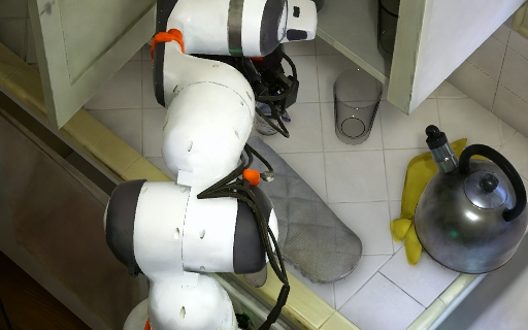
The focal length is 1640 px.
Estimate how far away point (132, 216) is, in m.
2.014
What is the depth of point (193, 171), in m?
2.025
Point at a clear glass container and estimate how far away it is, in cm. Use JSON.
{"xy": [353, 113], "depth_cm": 288.3}
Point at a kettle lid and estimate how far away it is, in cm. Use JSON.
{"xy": [493, 195], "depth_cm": 276.7}
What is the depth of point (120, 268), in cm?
326.8
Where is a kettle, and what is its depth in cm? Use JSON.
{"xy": [488, 245], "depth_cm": 277.1}
